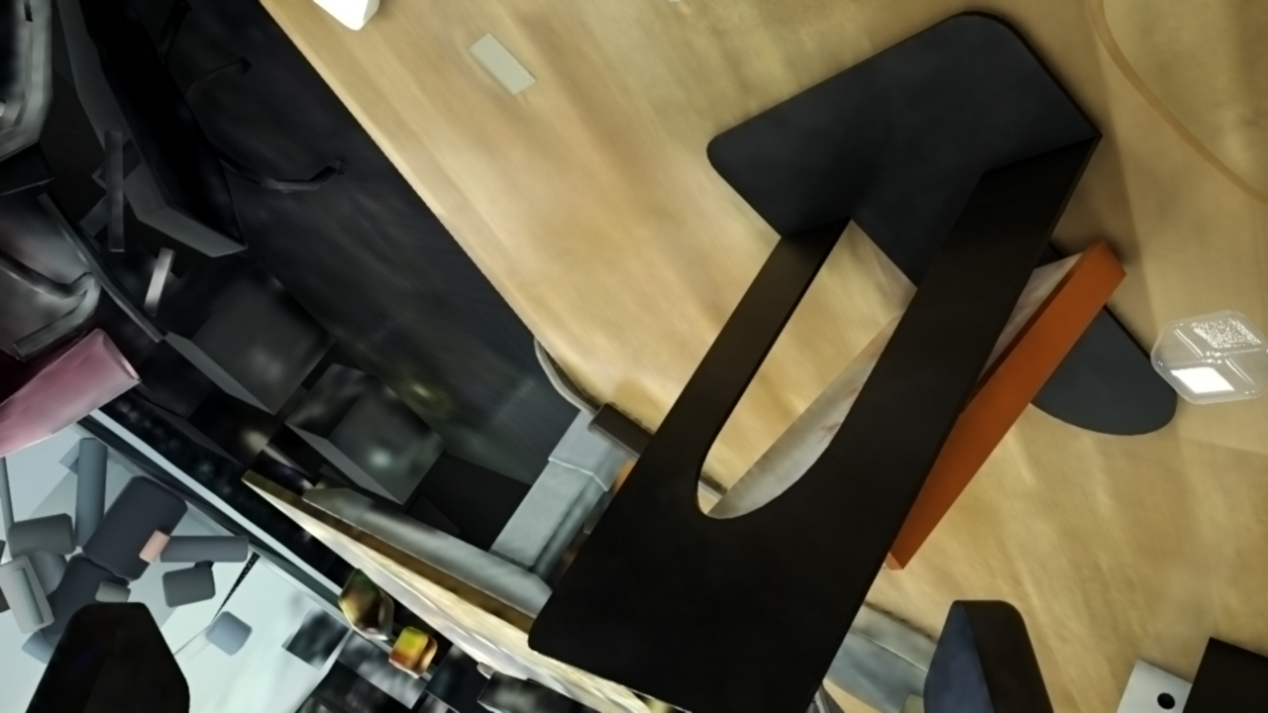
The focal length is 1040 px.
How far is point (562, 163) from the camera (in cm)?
38.4
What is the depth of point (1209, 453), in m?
0.312
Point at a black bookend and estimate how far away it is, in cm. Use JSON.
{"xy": [964, 92], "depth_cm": 24.6}
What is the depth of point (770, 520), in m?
0.230
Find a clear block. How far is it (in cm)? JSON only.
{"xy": [1199, 360], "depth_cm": 25.6}
